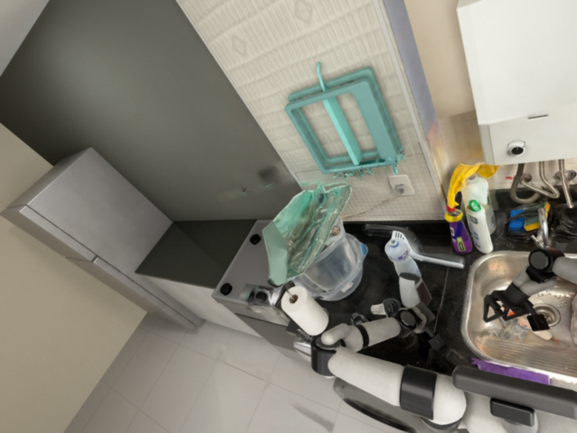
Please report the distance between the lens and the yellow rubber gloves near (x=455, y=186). about 1.19m
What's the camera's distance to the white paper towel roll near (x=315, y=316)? about 1.35m
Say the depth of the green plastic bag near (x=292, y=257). about 1.24m
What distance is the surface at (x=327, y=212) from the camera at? about 1.34m
